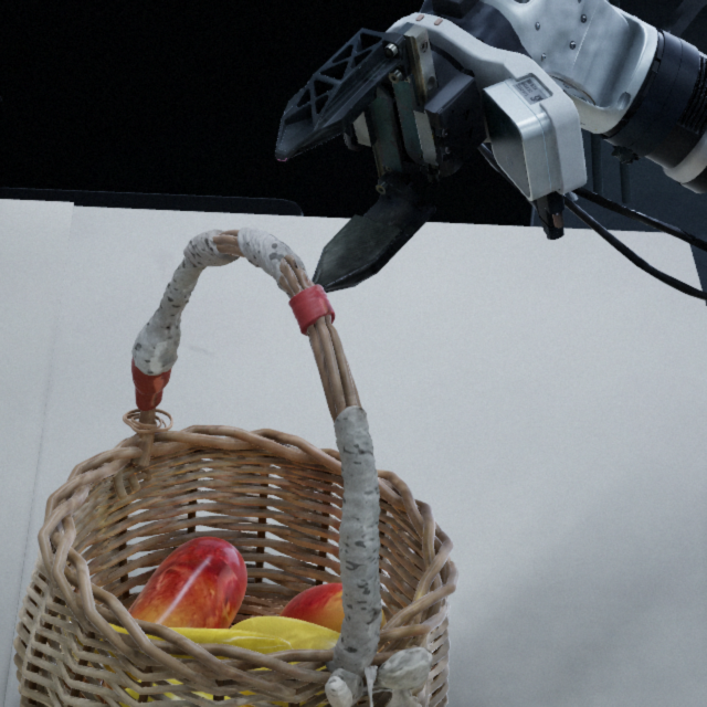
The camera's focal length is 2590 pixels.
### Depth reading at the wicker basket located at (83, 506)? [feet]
About 4.1 ft

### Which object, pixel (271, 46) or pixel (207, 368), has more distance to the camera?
Pixel (271, 46)

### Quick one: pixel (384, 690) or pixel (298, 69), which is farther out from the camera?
Pixel (298, 69)

